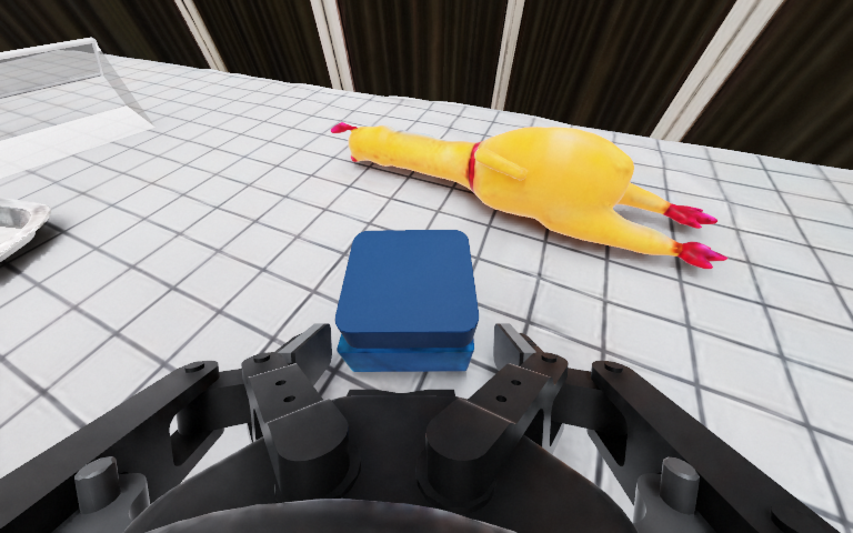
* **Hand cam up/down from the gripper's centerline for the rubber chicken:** Up.
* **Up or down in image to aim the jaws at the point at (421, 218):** Up.
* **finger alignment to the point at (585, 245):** Right 0.133 metres, up 0.046 metres.
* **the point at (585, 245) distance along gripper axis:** 0.071 metres.
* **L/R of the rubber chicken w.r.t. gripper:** Right.
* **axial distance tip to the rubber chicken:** 0.051 metres.
